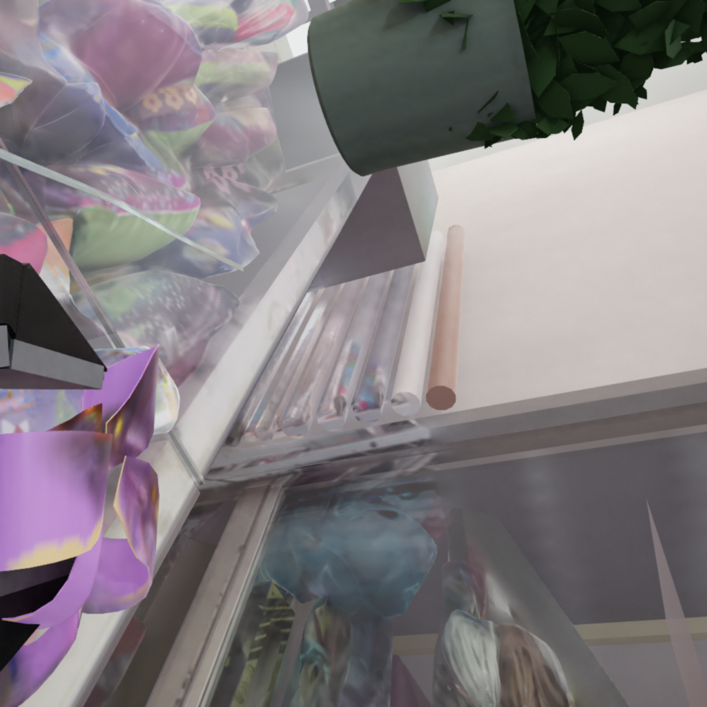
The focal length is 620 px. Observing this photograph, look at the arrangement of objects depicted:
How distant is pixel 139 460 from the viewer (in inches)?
6.39

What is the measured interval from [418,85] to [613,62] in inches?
8.79

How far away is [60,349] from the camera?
140 mm

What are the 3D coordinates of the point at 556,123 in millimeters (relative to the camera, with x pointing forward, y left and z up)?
(734, -241, 273)

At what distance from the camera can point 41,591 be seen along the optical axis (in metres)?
0.13

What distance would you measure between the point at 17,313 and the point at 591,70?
734 millimetres

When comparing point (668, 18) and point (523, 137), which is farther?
point (523, 137)

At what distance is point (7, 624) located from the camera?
12.2 centimetres

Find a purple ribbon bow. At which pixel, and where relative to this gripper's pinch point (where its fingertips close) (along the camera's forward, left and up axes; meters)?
(63,516), offset (-0.057, -0.031, 0.002)

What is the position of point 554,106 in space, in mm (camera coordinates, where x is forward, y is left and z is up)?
(716, -232, 286)

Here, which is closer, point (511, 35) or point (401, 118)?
point (511, 35)

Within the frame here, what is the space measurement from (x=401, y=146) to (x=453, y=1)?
169 millimetres

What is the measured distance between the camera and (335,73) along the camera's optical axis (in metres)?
0.74

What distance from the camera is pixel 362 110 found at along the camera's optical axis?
747 mm

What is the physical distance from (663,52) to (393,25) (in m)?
0.31

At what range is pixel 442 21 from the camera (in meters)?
0.69

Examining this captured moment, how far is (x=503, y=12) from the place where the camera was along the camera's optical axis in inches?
26.22

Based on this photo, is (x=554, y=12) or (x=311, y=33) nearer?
(x=554, y=12)
